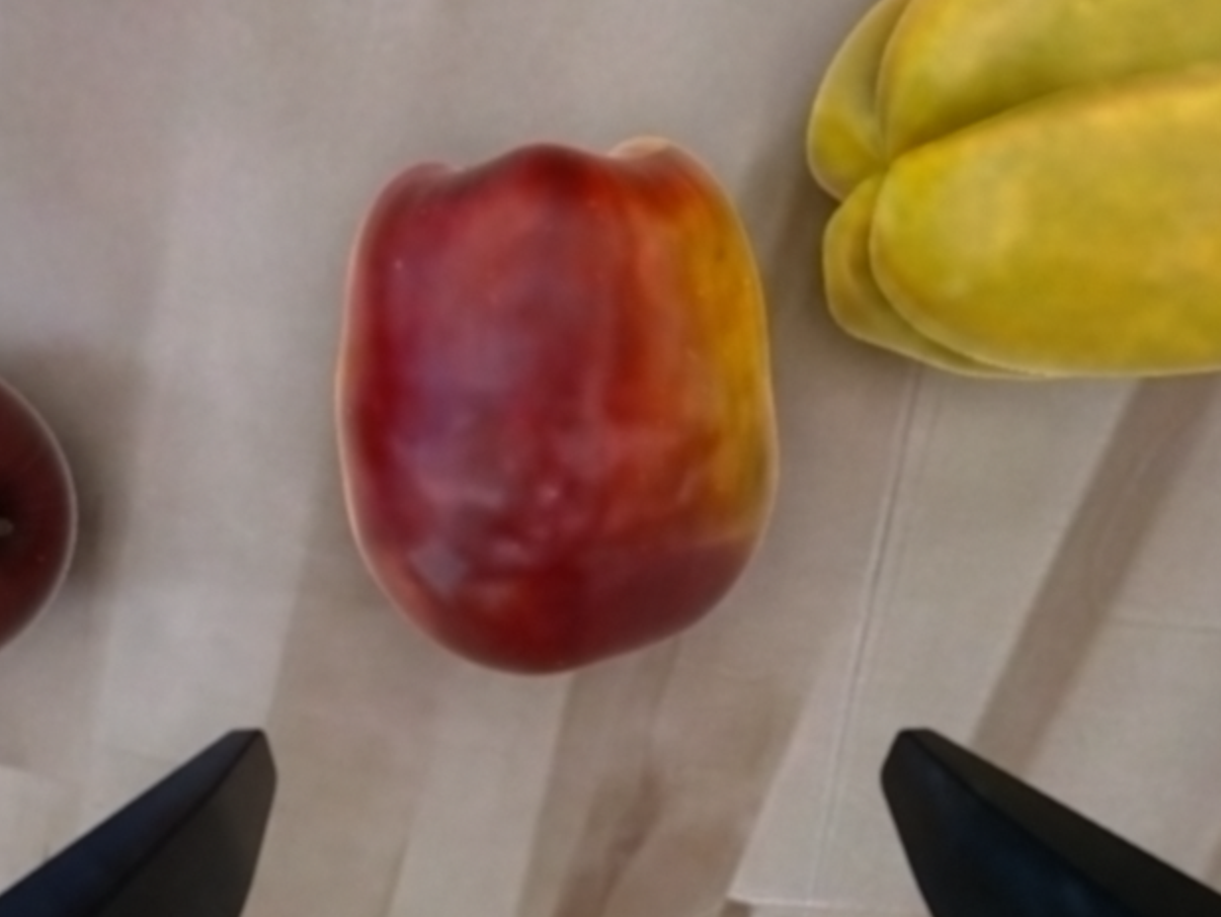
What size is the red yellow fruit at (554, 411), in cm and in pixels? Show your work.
Physical size ≈ 7.6 cm
Opposite edges: (530, 144), (579, 669)
Size in pixels = √((579 − 530)² + (669 − 144)²) = 527 px
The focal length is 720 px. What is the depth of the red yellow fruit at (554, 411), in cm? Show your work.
Depth = focal length × physical size ÷ size in pixels = 720 × 7.6 ÷ 527 = 10.4 cm
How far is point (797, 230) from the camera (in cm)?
15.8
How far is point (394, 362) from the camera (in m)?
0.101
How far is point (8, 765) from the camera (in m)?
0.191
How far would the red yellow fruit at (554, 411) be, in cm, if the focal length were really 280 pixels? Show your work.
Depth = focal length × physical size ÷ size in pixels = 280 × 7.6 ÷ 527 = 4.0 cm
